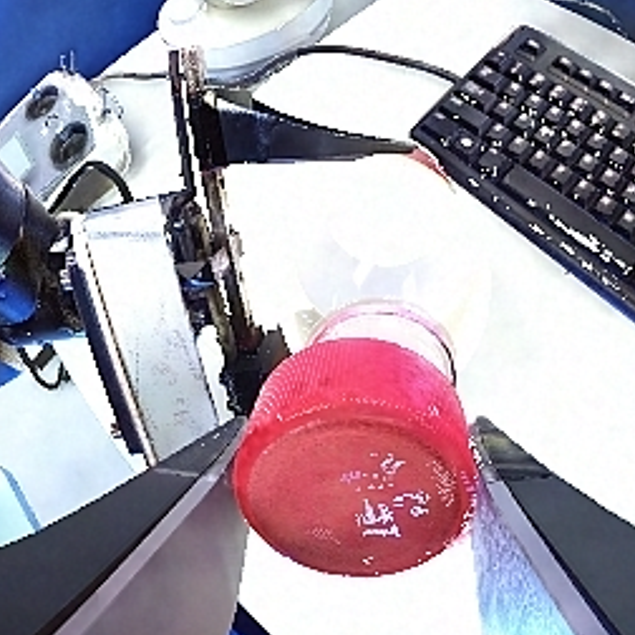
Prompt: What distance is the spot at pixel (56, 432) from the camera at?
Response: Approx. 1.276 m

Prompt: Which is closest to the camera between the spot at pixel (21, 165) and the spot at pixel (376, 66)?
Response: The spot at pixel (376, 66)

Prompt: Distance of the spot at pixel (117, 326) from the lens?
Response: Approx. 0.129 m

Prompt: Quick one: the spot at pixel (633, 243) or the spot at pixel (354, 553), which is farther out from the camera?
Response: The spot at pixel (633, 243)

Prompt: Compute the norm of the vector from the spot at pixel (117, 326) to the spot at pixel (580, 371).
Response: Approx. 0.280 m

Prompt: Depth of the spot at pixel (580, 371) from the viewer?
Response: Approx. 0.308 m

